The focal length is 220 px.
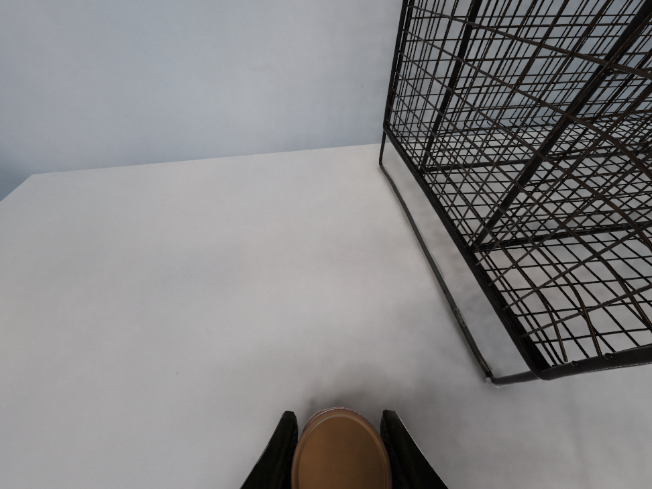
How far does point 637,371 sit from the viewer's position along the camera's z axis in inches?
4.82

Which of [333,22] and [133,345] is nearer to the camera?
[133,345]

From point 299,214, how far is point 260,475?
176mm

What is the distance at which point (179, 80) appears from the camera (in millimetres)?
215

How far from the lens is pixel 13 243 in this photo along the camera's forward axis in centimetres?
19.4

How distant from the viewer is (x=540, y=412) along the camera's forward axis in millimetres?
112

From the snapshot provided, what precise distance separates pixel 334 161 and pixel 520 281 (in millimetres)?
215

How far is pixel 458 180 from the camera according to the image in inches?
9.41

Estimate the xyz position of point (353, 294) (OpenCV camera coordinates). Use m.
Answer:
(0.020, 0.036, 0.157)

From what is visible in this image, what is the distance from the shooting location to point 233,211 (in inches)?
8.44

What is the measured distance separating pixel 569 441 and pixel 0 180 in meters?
0.547

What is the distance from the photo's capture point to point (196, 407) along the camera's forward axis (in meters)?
0.118

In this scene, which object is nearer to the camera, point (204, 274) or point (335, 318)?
point (335, 318)

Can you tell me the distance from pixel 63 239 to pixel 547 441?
14.41 inches

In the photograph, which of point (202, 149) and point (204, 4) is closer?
point (204, 4)

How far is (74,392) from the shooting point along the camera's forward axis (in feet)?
0.407

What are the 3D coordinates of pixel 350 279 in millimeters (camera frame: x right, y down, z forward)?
(19, 27, 165)
